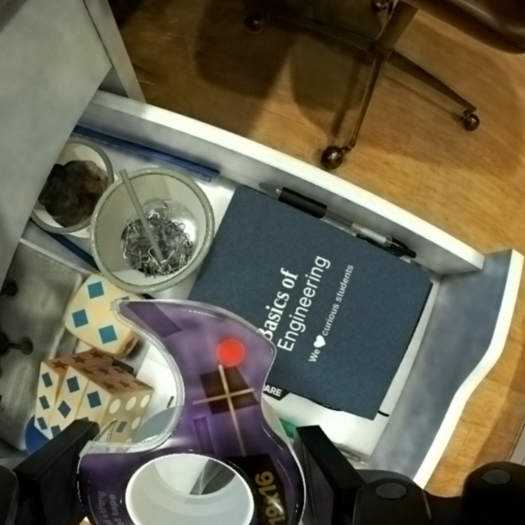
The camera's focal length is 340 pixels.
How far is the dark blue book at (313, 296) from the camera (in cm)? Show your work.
Actual size ≈ 12.9 cm
Opposite edges: (274, 386), (343, 230)
Size in the image = √((343 - 274)² + (386 - 230)²) = 171 px
Depth = focal length · actual size / size in the image = 340 · 12.9 / 171 = 25.6 cm
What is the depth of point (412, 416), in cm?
23.4
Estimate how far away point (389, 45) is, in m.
0.680
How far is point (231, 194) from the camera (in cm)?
28.8
